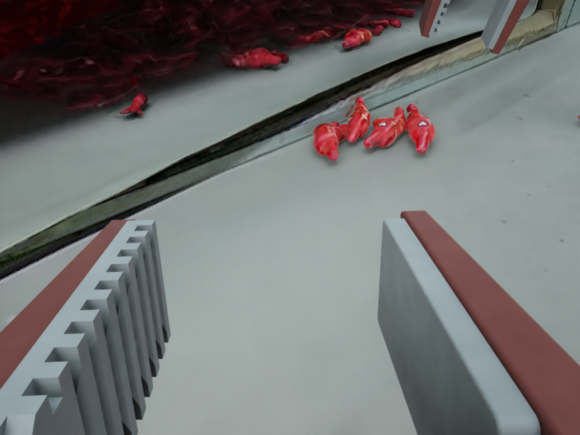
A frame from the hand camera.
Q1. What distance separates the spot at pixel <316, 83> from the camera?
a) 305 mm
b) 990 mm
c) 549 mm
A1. a

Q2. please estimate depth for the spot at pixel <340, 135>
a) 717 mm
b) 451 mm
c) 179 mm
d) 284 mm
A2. d

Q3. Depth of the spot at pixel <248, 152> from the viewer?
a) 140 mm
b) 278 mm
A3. b

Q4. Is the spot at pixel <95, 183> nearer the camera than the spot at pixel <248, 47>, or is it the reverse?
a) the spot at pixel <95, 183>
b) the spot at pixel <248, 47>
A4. a

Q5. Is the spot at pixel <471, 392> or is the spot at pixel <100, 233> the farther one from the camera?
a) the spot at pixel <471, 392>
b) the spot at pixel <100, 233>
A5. b

